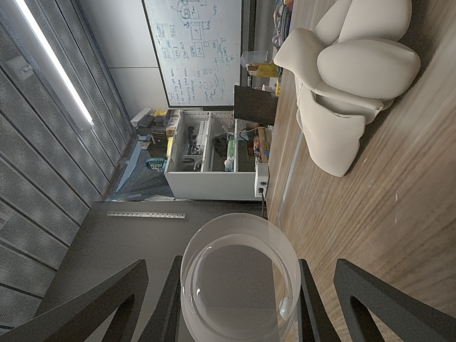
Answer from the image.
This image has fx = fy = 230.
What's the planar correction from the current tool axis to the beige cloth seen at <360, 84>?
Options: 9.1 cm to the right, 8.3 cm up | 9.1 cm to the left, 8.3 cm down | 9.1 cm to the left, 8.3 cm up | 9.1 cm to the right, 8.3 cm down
9.1 cm to the right, 8.3 cm up
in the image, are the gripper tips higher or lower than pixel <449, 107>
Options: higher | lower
lower
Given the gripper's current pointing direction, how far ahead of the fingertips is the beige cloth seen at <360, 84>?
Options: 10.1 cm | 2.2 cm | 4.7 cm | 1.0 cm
10.1 cm
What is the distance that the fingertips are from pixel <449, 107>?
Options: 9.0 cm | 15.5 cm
15.5 cm
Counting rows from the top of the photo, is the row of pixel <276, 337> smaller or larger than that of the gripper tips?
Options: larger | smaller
larger
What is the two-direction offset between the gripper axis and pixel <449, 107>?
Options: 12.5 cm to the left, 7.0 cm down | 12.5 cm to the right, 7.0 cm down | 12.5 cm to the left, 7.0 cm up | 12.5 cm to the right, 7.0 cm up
12.5 cm to the right, 7.0 cm up
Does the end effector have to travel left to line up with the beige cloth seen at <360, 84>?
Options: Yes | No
No
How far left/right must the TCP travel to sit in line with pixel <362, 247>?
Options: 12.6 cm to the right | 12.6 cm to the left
12.6 cm to the right
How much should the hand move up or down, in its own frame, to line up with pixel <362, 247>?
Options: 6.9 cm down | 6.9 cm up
6.9 cm down
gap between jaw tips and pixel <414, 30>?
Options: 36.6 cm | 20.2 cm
20.2 cm
